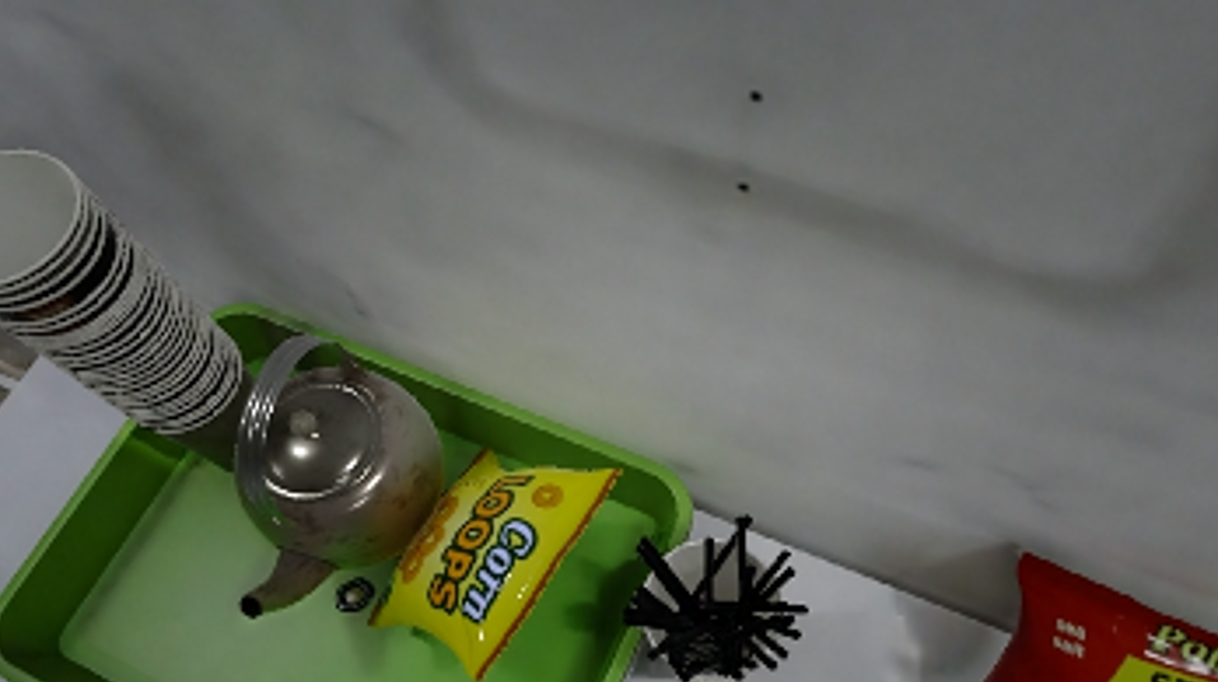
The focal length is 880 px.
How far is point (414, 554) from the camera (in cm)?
50.5
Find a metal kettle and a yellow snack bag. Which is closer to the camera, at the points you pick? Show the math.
Metal kettle: pixel (407, 494), depth ≈ 50.5 cm
Yellow snack bag: pixel (498, 585), depth ≈ 45.7 cm
Depths: 45.7 < 50.5
Closer: yellow snack bag
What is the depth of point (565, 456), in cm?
55.4
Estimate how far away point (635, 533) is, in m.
0.557
